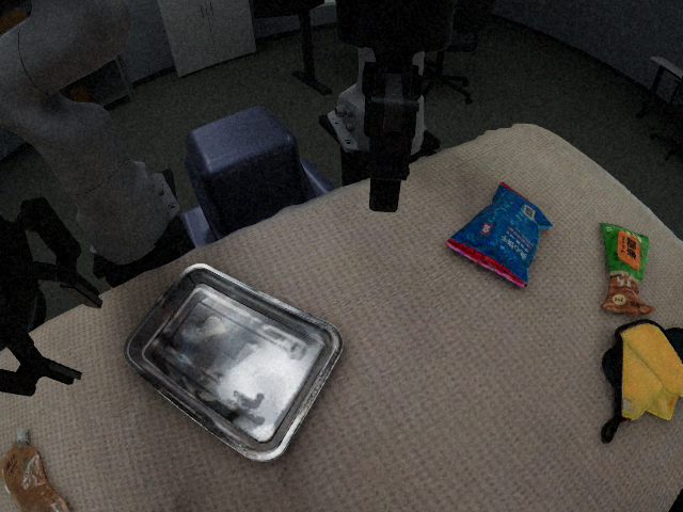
How far does the camera sit from the silver tray at (x=263, y=366)? [m]
0.366m

What's the camera's distance to the blue snack bag at (x=496, y=242)? [m]
0.428m

Can you measure the point at (x=506, y=505) to the silver tray at (x=263, y=366)? [m]
0.317m

what is distance of the point at (x=401, y=59) to the camera
[m]
0.165m

The point at (x=428, y=21): less than 0.09m from camera?
No

the camera and the point at (x=506, y=505) less than 0.1m apart?
No

Check whether the distance from the camera to the point at (x=432, y=475) is below 0.4m.
Yes

Which one is farther, camera-wise: the point at (x=239, y=156) or the point at (x=54, y=332)?
The point at (x=239, y=156)

